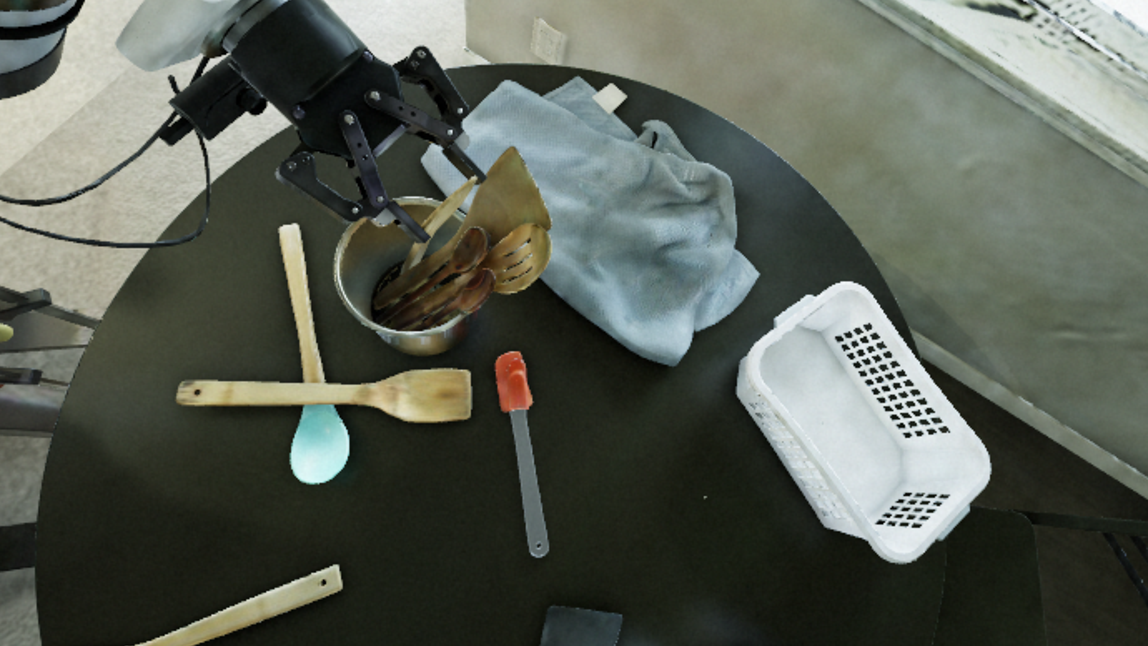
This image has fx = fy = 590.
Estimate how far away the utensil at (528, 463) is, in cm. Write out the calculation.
Actual size ≈ 23.2 cm
Edge pixels: (506, 353), (546, 552)
Apparent size = √((546 − 506)² + (552 − 353)²) = 203 px
Depth = focal length × actual size ÷ apparent size = 590 × 23.2 ÷ 203 = 67.4 cm
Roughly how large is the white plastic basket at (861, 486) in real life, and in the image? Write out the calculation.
Actual size ≈ 30.8 cm
Edge pixels: (777, 316), (943, 538)
Apparent size = √((943 − 777)² + (538 − 316)²) = 277 px
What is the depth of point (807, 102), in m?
1.173
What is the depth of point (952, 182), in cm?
115.7
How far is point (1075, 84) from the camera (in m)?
0.920
